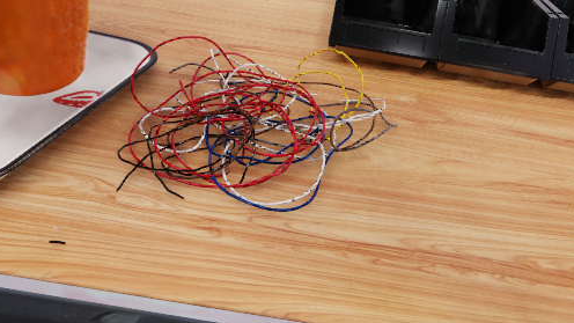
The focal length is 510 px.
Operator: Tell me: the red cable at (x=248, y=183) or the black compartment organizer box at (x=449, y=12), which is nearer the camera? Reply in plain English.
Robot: In the comparison between the red cable at (x=248, y=183) and the black compartment organizer box at (x=449, y=12), the closer to the camera is the red cable.
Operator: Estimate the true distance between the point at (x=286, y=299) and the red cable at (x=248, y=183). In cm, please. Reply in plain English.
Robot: The Euclidean distance from the point at (x=286, y=299) to the red cable at (x=248, y=183) measures 9.9cm.
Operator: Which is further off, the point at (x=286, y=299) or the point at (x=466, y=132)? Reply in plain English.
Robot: Of the two, the point at (x=286, y=299) and the point at (x=466, y=132), the farther is the point at (x=466, y=132).
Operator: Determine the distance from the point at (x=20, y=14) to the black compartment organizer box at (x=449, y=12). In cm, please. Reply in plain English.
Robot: The straight-line distance between the point at (x=20, y=14) and the black compartment organizer box at (x=449, y=12) is 42.8cm.
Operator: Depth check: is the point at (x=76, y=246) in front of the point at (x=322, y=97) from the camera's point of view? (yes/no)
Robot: Yes
